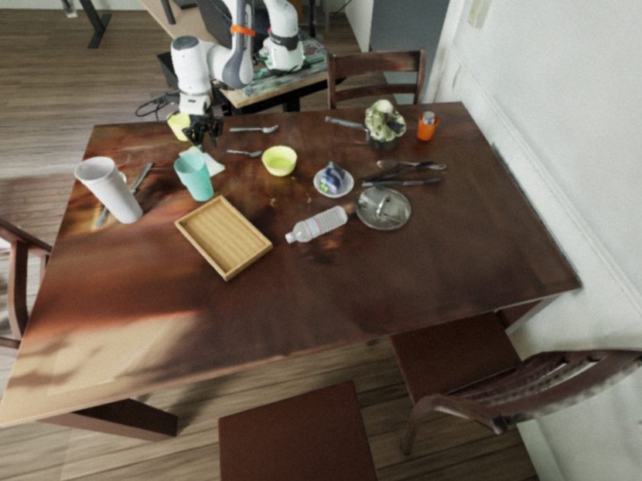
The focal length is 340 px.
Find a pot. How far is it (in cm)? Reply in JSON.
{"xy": [394, 143], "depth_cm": 130.6}
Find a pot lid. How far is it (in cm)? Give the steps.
Pixel: (372, 202)
Edges: (355, 208), (410, 208)
Apparent span = 410 - 355 = 55 px
Actual span ≈ 19.2 cm
Distance from the camera = focal length × actual span / apparent span = 340 × 19.2 / 55 = 118.7 cm
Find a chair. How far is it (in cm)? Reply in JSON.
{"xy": [459, 377], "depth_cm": 112.6}
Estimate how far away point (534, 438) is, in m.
1.360
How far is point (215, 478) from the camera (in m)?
1.267
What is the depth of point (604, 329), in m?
0.994
